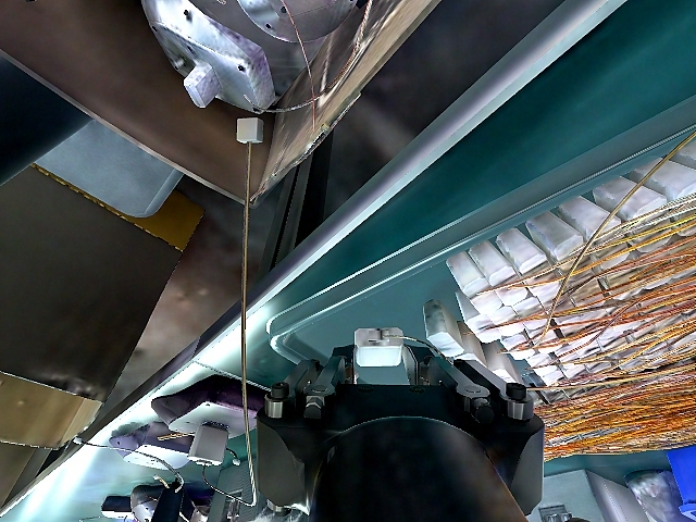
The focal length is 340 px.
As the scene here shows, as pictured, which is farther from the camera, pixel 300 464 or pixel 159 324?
pixel 159 324

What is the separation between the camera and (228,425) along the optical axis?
13.18 inches

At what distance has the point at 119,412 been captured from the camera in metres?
0.40

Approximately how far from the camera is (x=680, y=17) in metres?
0.12

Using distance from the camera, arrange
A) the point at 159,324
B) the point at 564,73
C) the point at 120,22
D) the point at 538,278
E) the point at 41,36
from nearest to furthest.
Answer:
the point at 564,73 < the point at 538,278 < the point at 41,36 < the point at 120,22 < the point at 159,324

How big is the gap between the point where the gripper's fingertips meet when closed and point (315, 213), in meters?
0.31

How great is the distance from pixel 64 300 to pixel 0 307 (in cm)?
9.3

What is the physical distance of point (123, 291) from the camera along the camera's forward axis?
2.571 feet

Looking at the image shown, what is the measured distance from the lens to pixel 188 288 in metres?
1.37

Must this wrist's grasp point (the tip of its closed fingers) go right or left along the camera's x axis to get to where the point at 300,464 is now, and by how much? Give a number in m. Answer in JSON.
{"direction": "left", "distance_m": 0.033}

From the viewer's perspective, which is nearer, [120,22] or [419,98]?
[120,22]

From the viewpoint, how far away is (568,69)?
0.446ft

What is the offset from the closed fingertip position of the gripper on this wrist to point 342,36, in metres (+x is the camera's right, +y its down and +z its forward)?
(-0.027, -0.304, 0.145)

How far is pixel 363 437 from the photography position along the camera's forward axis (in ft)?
0.26

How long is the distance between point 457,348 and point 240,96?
30.0 centimetres

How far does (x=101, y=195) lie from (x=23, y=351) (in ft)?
1.15

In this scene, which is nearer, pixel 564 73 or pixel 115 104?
pixel 564 73

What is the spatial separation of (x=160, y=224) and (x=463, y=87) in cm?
87.2

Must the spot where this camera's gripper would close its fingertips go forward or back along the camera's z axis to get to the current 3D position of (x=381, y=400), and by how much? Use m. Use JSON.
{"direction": "back", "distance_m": 0.106}

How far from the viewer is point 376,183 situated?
0.628 ft

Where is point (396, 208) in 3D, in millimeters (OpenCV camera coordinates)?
(26, -29, 184)

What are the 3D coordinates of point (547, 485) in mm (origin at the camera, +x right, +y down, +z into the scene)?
(305, 343, 518)

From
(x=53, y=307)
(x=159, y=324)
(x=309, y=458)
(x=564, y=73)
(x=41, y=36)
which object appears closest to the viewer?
(x=309, y=458)

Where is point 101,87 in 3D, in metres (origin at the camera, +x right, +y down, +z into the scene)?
(-0.202, -0.142, 0.279)

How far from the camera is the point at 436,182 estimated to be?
173 millimetres

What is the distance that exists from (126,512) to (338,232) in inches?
31.93

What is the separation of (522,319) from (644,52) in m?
0.13
